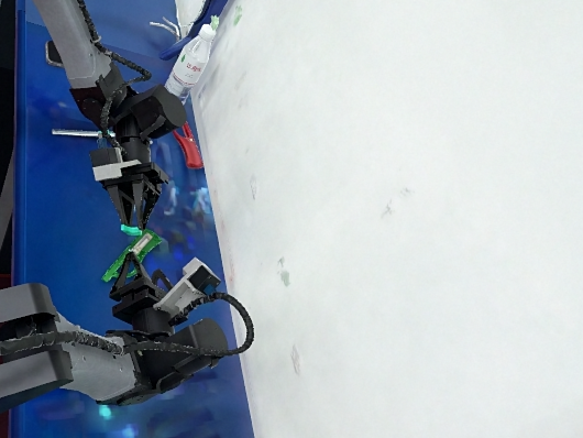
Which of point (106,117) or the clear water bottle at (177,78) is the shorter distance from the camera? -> point (106,117)
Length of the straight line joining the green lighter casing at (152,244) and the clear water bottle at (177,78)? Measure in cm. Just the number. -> 41.9
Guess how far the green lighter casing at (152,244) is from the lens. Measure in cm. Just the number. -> 107.3
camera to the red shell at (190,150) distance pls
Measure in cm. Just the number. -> 125.3
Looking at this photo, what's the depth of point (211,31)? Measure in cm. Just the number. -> 120.5
